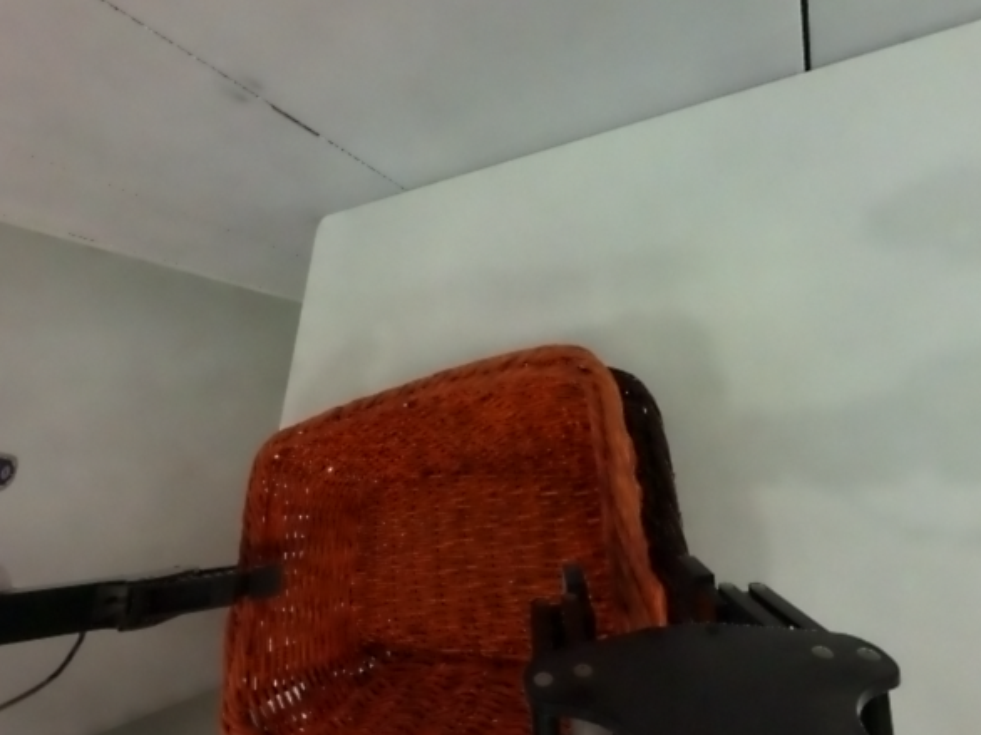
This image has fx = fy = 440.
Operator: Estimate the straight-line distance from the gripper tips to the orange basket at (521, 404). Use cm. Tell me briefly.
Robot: My estimate: 11.3 centimeters.
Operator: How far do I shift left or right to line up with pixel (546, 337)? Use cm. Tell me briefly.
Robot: Probably 1.7 centimeters left.
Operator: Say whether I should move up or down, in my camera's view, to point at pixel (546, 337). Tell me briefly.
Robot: Should be up.
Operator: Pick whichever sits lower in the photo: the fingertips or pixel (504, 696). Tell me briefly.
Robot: Pixel (504, 696) is lower in the photo.
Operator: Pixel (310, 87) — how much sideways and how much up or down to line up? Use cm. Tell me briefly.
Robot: About 22.0 centimeters left and 33.0 centimeters up.
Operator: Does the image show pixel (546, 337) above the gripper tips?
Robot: Yes.
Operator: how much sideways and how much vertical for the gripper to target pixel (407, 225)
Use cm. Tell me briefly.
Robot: Roughly 16.8 centimeters left and 26.0 centimeters up.
